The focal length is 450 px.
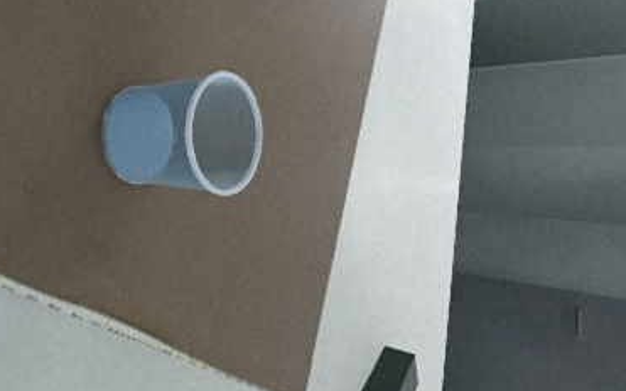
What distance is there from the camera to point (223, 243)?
48.1 cm

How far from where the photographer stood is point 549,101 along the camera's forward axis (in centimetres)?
222.6

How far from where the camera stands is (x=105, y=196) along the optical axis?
334mm

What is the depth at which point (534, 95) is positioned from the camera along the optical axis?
226.2 cm

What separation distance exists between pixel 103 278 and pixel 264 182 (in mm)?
244

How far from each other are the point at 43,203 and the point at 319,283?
18.24 inches

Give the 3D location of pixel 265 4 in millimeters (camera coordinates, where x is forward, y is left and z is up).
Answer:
(528, 60, 235)

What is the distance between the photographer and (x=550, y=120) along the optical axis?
2188mm

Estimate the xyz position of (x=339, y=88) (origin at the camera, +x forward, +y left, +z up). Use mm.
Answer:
(738, -34, 174)

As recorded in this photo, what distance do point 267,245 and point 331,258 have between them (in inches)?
7.34

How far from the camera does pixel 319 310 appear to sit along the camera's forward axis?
69.8 cm

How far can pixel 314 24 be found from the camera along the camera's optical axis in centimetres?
65.0

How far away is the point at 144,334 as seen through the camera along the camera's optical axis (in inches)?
15.22

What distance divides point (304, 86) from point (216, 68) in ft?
0.654
